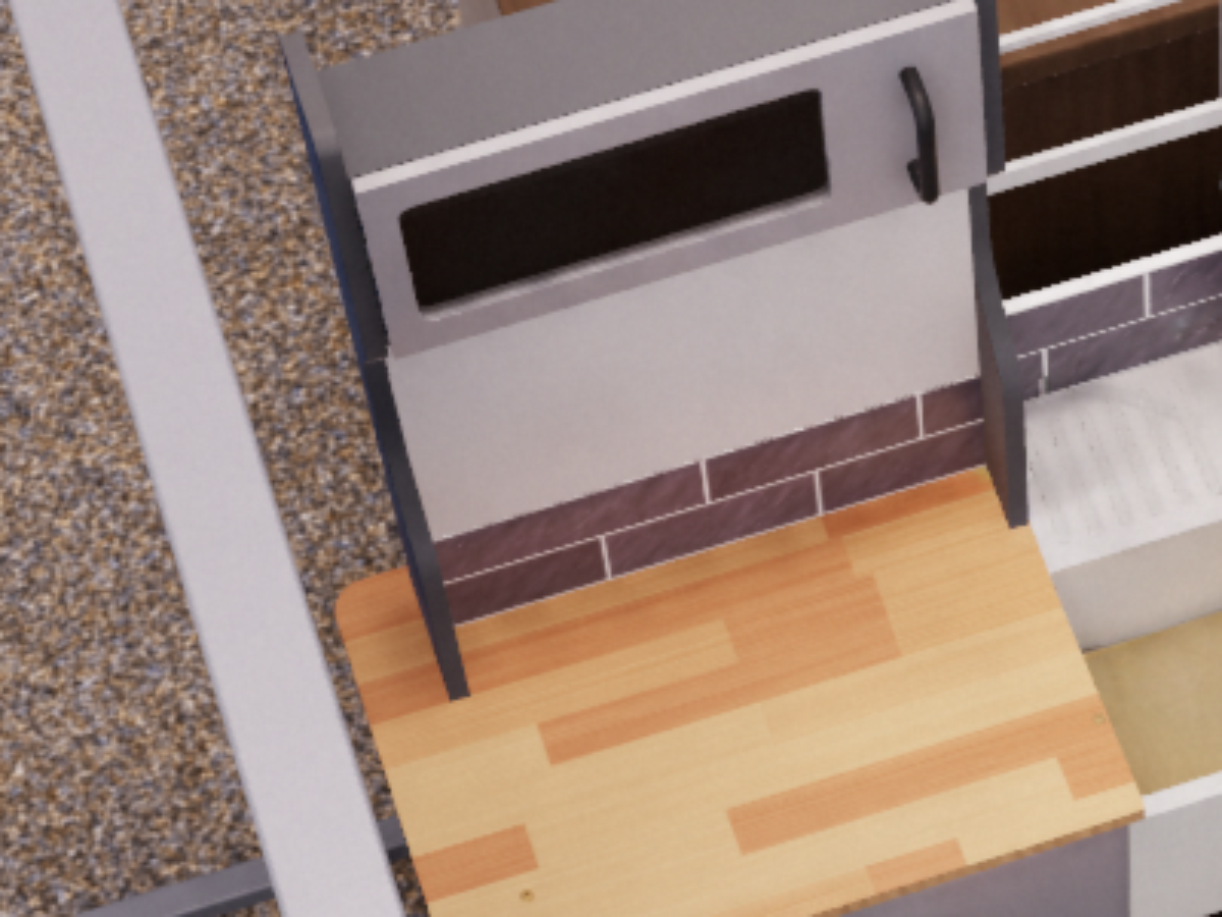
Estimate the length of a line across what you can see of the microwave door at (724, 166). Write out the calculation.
True size: about 32.1 cm
Edges: (373, 270), (983, 90)
Apparent size = sqrt((983 - 373)^2 + (270 - 90)^2) = 636 px
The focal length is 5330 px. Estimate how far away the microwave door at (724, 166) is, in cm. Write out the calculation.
Distance = focal length * true size / apparent size = 5330 * 32.1 / 636 = 269.0 cm
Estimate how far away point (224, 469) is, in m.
2.137
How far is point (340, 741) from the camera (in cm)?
206.7
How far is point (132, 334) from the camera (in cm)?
217.5
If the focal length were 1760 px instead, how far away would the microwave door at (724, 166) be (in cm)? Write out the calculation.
Distance = focal length * true size / apparent size = 1760 * 32.1 / 636 = 88.8 cm
